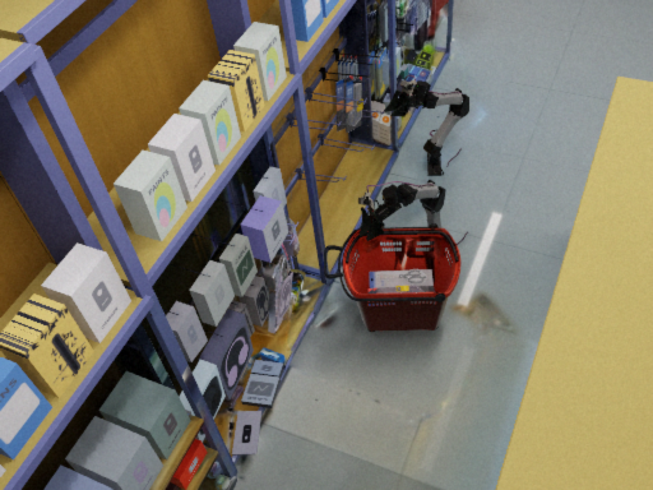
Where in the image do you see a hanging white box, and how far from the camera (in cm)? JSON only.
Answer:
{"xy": [207, 295], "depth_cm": 240.1}

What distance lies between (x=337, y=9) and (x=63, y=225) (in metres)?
1.422

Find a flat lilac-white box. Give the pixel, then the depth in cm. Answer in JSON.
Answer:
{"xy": [244, 434], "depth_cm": 285.3}

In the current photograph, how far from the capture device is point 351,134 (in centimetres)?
396.9

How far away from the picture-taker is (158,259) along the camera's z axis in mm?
1923

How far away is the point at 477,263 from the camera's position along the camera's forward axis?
11.156 ft

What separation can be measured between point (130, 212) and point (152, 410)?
25.48 inches

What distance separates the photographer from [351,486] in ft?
8.989

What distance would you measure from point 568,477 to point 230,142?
1352mm

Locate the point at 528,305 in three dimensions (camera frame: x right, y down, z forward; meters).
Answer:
(0.931, 0.279, 3.215)

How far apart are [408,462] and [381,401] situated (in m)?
0.289

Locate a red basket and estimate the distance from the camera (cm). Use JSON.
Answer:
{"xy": [390, 318], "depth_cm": 304.8}

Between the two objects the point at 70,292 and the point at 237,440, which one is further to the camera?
the point at 237,440

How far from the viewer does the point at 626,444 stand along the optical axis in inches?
71.12

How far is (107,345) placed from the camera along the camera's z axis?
175.5 centimetres

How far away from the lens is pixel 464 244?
348.6cm

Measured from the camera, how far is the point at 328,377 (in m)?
3.067

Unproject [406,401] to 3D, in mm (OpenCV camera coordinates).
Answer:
(338, 662, 2957)

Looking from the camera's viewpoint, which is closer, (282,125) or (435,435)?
(435,435)
